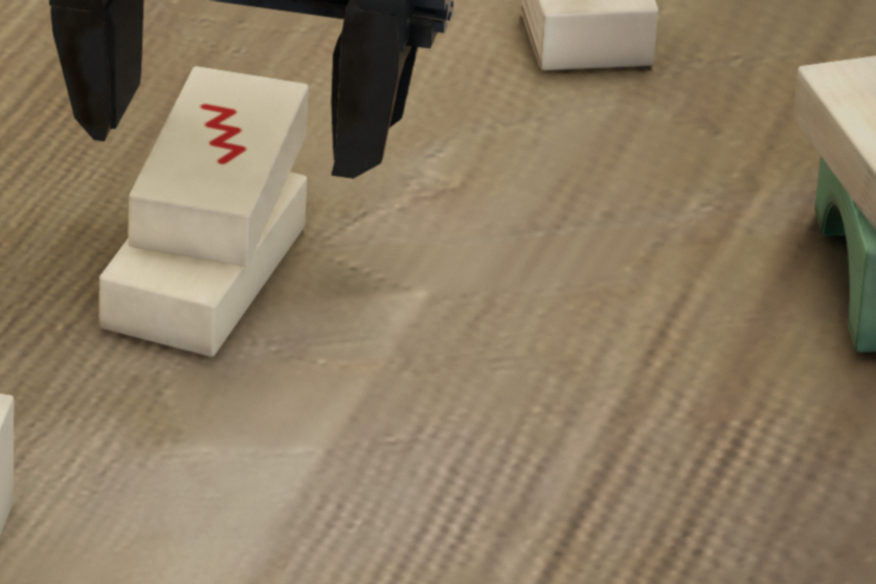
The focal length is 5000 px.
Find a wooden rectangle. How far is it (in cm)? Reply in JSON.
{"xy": [239, 120], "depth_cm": 119.6}
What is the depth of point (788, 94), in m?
1.27
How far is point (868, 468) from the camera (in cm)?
113.9
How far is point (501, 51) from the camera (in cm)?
128.2
